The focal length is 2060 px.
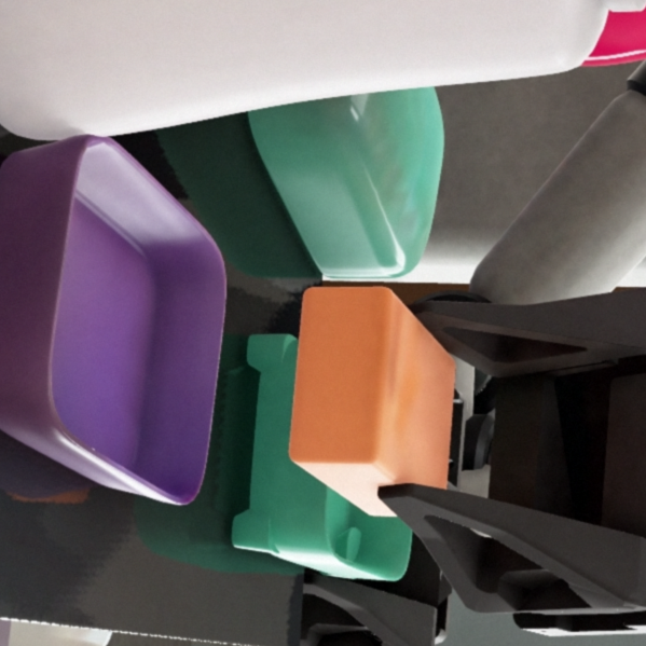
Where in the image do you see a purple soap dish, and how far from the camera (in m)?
(119,366), 0.558 m

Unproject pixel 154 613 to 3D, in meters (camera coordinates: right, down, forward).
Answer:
(-0.049, 0.084, 0.594)

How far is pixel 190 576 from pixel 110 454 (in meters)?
0.08

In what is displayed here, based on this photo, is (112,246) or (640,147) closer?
(112,246)

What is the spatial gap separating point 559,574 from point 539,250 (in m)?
0.35

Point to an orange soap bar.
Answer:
(382, 392)

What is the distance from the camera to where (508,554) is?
62.4cm

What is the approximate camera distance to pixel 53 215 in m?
0.48

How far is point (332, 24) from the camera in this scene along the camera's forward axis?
1.470ft

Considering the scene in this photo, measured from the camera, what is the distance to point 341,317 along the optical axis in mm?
572

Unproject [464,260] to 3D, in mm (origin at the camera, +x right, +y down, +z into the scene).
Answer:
(84, -37, 1230)

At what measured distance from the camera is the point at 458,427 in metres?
0.82

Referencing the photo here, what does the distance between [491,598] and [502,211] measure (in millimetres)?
607

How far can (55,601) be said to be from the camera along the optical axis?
0.53 m

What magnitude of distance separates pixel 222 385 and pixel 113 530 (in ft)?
0.30

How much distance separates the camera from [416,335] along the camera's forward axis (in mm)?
595

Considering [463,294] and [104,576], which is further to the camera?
[463,294]

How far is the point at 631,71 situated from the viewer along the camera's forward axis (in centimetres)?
120.7
